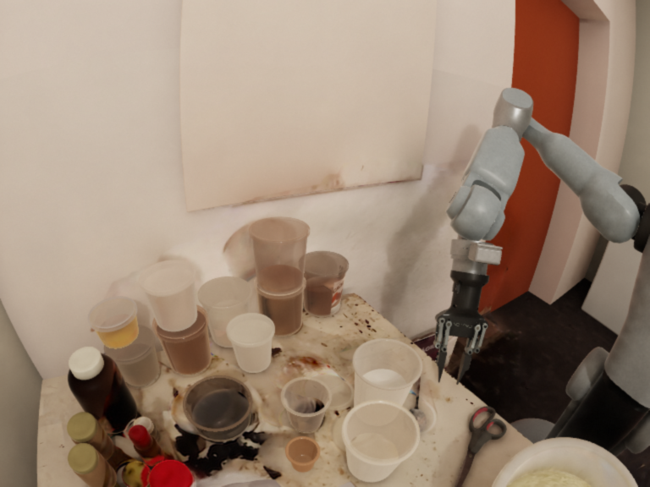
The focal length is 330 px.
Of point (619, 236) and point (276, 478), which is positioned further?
point (619, 236)

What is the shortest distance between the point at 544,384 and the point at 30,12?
7.840ft

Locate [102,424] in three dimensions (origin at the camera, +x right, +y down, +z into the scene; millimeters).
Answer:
(-372, 303, 414)

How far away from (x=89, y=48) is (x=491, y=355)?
2123 millimetres

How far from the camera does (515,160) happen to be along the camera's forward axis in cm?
55.7

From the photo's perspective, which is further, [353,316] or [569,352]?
[569,352]

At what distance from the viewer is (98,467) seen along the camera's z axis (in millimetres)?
323

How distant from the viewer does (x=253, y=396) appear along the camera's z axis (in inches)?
22.29

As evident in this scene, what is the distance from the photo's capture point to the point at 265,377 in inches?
24.11

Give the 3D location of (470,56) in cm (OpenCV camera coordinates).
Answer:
(42.9, -55.4, 81.3)

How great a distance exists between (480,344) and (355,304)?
1.274ft

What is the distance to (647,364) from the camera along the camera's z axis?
376 mm

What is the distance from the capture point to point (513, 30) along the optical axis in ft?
2.794

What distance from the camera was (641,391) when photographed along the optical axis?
1.256ft

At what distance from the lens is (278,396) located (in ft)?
1.881

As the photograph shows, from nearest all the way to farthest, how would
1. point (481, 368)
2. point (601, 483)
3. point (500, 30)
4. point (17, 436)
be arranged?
point (601, 483)
point (17, 436)
point (500, 30)
point (481, 368)

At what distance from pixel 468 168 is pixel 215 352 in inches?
24.69
